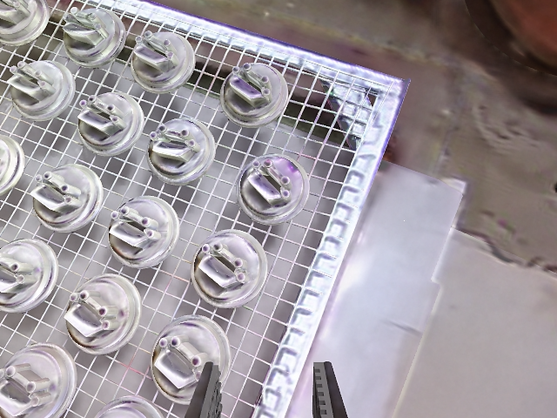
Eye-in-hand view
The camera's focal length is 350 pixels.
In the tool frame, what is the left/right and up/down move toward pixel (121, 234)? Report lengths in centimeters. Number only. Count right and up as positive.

[-12.9, 1.2]

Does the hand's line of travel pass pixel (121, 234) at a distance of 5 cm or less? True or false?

false

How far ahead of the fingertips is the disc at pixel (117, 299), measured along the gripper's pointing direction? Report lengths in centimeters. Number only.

14.6

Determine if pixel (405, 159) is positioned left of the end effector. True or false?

false

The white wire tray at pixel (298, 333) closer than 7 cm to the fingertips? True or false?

false

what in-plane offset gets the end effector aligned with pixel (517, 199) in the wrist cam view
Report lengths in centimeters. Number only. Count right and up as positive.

[25.4, 2.4]

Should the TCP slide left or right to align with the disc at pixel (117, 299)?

left

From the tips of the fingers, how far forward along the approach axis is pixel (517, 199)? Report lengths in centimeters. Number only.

23.6

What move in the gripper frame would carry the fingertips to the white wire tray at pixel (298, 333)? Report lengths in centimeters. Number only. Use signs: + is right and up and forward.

[2.1, -6.1, 12.6]

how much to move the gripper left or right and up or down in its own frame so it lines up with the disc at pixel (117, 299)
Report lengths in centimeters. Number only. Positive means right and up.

[-13.2, -4.1]

